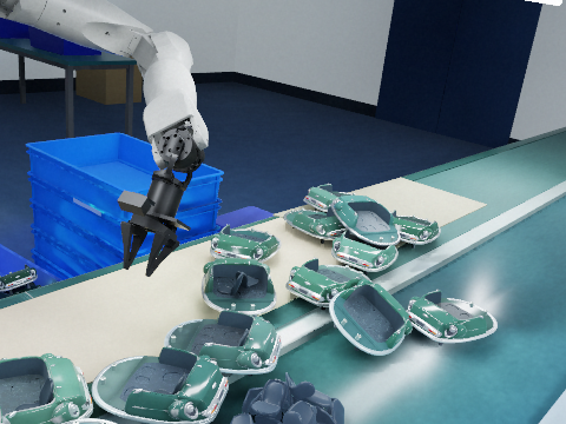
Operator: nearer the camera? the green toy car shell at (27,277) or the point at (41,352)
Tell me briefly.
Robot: Looks like the point at (41,352).
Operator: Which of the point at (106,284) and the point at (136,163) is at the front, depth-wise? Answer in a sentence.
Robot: The point at (106,284) is nearer.
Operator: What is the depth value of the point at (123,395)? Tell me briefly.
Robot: About 87 cm from the camera.
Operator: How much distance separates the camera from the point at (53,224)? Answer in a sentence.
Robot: The depth is 211 cm.
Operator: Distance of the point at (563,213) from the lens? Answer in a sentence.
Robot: It's 210 cm away.
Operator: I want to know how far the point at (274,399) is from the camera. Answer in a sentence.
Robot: I'd estimate 89 cm.
